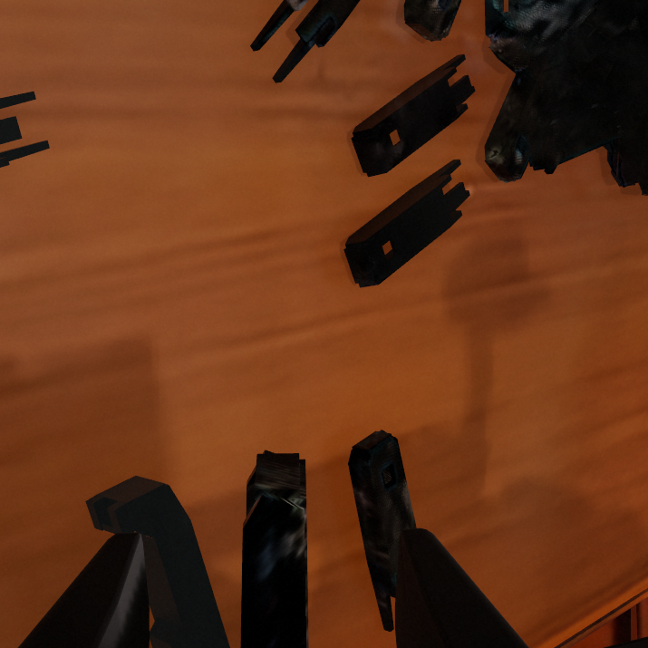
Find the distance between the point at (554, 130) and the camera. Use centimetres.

32.3 centimetres

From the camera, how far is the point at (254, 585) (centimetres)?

13.0 centimetres

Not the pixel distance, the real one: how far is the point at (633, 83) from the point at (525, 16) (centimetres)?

5.3 centimetres

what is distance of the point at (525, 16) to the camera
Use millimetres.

306 millimetres

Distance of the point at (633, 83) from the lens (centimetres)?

33.7 centimetres

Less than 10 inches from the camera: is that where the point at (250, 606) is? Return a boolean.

true

